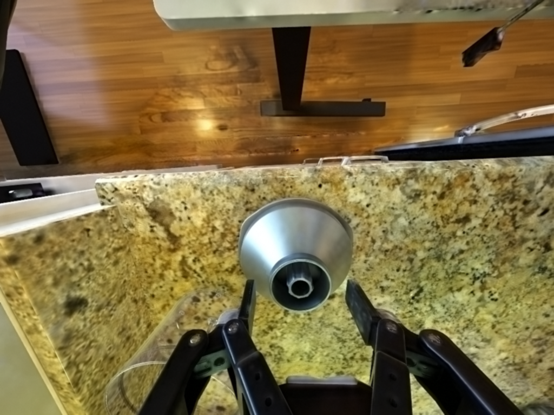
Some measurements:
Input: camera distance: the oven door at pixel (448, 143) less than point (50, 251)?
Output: No
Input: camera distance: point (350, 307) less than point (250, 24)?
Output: Yes
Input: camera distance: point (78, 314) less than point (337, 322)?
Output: Yes
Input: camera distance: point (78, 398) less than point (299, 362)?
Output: Yes
